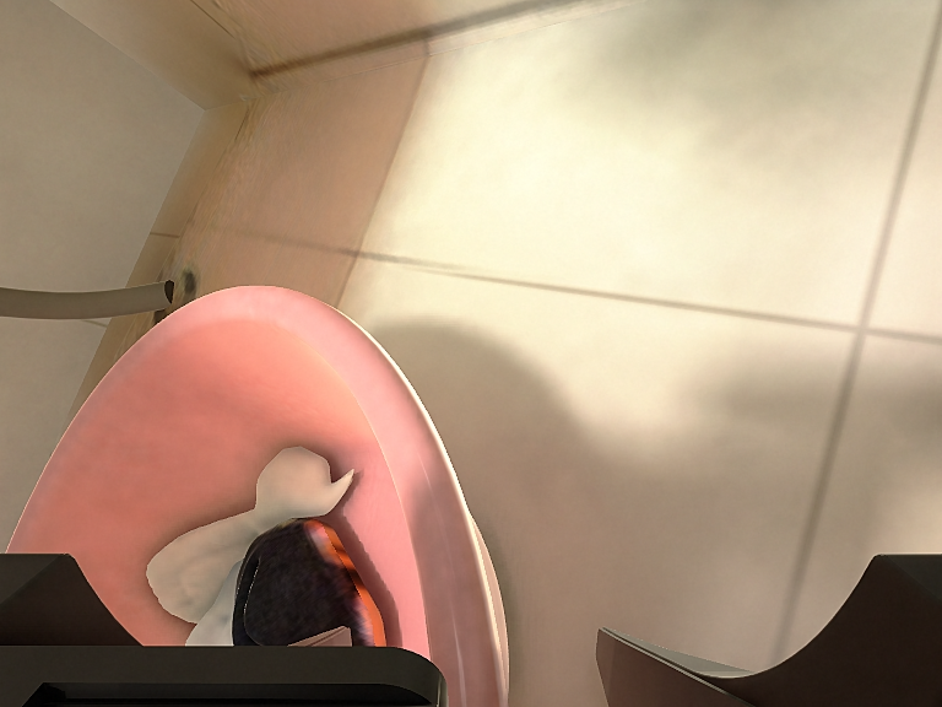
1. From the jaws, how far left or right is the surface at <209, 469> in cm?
16.3 centimetres left.
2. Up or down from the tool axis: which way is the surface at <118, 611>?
Down.
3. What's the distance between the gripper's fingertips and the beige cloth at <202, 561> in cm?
21.5 centimetres.
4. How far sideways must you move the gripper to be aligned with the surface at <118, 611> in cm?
20.7 centimetres left.
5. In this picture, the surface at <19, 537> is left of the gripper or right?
Left.
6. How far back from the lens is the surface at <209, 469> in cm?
29.0 centimetres.
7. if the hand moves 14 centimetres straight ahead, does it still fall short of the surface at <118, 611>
Nope.
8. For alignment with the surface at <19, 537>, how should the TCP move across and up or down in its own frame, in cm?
24.7 centimetres left / 4.8 centimetres down.
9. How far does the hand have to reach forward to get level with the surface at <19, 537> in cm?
10.0 centimetres.
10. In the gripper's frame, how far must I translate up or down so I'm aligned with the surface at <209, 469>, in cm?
3.3 centimetres down.
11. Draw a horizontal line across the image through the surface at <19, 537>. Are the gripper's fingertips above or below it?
Below.
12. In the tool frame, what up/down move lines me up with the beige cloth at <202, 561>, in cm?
8.0 centimetres down.
